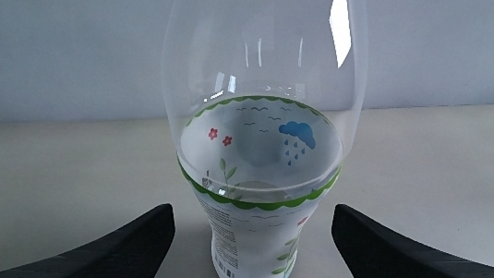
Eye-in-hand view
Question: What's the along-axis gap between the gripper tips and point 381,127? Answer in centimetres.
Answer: 23.3 centimetres

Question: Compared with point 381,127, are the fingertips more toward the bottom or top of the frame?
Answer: bottom

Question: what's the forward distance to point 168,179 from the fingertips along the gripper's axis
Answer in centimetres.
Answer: 12.4 centimetres

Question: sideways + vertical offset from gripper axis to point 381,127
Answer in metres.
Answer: right by 0.219 metres, up by 0.014 metres

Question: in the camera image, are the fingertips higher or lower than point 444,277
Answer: higher

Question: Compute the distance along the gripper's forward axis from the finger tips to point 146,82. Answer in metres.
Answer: 0.223 metres

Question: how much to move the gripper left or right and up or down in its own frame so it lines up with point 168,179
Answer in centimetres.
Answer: left by 10.3 centimetres, down by 3.1 centimetres

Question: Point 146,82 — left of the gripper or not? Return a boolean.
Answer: true

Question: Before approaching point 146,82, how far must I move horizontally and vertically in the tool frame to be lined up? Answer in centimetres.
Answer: left by 15.6 centimetres, up by 8.3 centimetres

